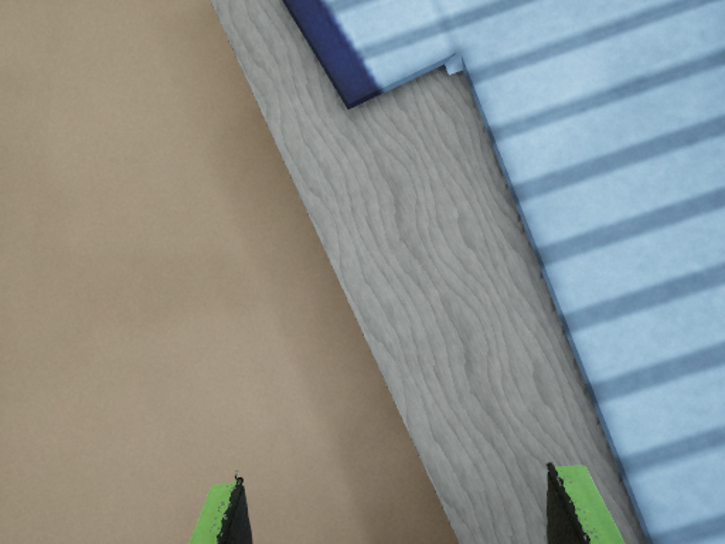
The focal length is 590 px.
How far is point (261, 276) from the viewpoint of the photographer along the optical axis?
331mm

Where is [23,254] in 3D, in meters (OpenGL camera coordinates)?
(-0.202, 0.011, -0.351)

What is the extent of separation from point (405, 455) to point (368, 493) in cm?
2.7

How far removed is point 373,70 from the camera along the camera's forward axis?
0.797ft

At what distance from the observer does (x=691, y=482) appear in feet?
0.652

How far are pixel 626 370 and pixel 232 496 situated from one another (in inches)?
5.65

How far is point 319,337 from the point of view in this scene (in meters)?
0.320

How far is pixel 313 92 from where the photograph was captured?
0.817 feet

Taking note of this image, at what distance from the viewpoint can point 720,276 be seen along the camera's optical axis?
8.30 inches

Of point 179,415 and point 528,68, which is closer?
point 528,68

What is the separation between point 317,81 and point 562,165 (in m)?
0.106

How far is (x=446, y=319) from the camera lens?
8.81 inches

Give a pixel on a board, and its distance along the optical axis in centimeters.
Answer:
[465,380], 21.9 centimeters

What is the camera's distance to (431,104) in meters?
0.242

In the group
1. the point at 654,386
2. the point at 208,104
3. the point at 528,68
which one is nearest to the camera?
the point at 654,386

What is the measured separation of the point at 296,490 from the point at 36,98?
0.946 ft

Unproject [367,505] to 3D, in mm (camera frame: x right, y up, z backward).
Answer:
(3, -119, -300)

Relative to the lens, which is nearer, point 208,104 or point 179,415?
point 179,415
